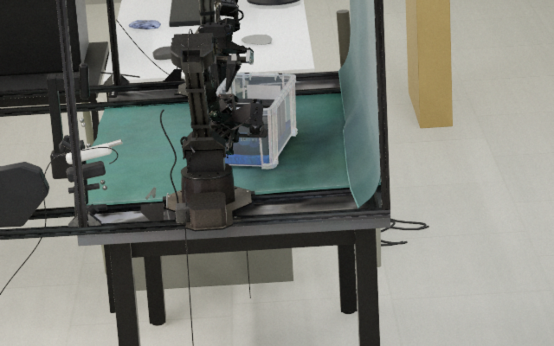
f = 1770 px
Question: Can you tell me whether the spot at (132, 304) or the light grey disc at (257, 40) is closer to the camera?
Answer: the spot at (132, 304)

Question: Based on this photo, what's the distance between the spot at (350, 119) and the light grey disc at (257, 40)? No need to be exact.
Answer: around 3 feet

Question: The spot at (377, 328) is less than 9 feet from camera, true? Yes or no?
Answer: no

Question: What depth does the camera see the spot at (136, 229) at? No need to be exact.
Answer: around 14 feet

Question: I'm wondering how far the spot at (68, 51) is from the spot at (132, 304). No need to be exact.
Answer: around 2 feet

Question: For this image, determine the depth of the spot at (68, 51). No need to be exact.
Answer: around 13 feet

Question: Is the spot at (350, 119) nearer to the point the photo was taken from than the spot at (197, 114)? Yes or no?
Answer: no

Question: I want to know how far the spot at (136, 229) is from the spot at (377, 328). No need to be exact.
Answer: around 2 feet

